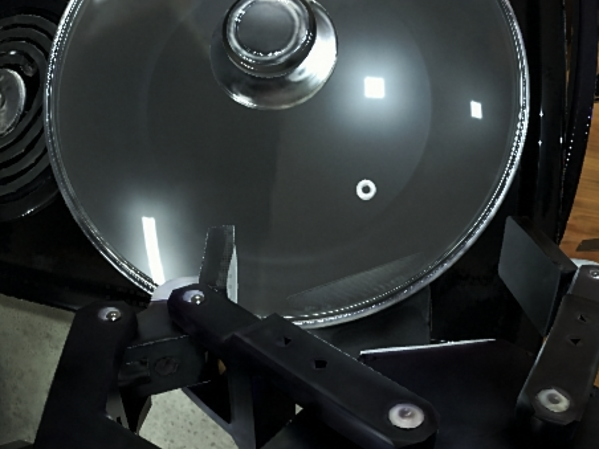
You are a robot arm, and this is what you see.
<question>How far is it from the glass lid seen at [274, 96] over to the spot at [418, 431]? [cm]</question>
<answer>18.7 cm</answer>
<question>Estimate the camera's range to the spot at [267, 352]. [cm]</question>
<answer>9.0 cm</answer>
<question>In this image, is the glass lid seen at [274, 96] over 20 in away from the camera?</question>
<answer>no</answer>
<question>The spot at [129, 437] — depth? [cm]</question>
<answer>7.5 cm</answer>
